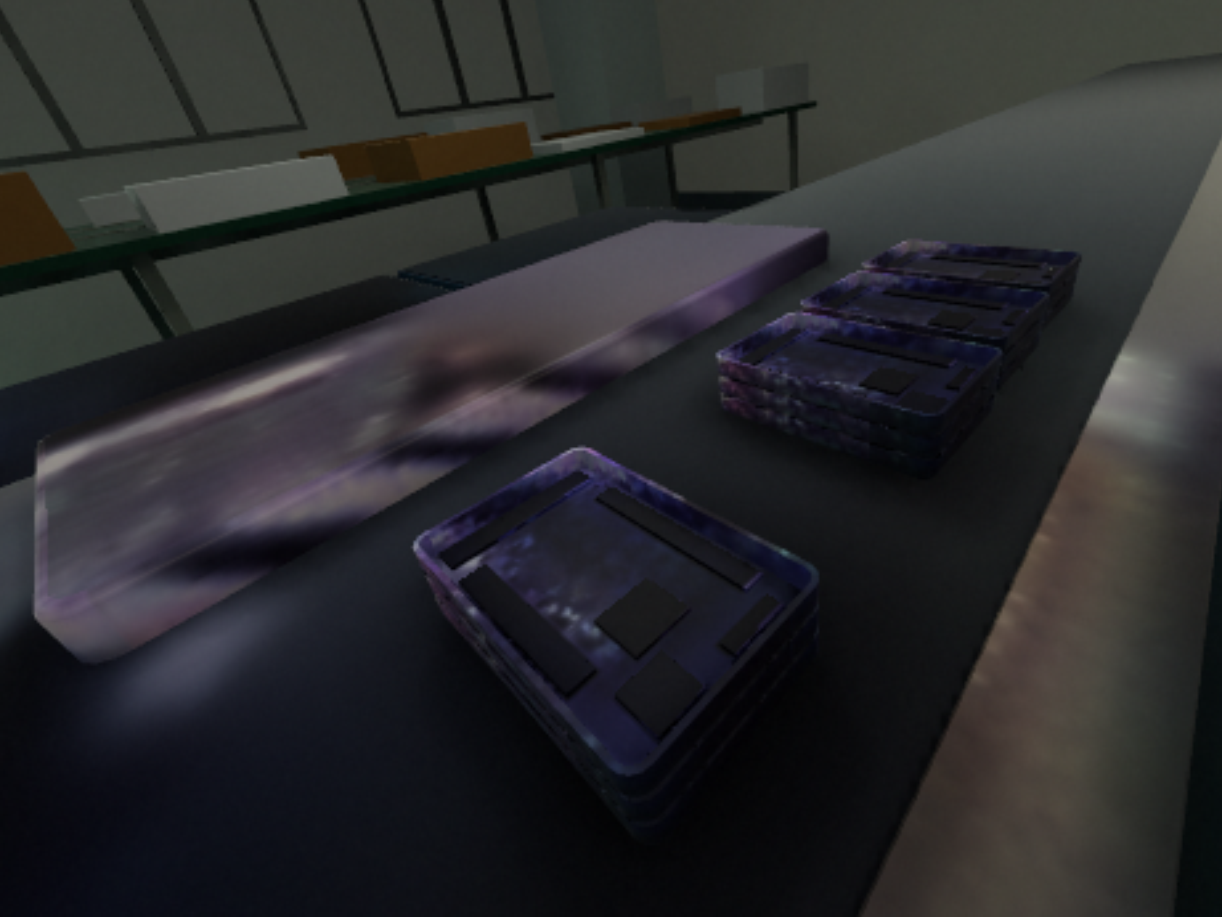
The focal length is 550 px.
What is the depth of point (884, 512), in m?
0.188
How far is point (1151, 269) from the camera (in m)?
0.346
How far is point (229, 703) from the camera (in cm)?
15.6
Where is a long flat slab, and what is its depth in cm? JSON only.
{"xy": [327, 459], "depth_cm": 22.1}
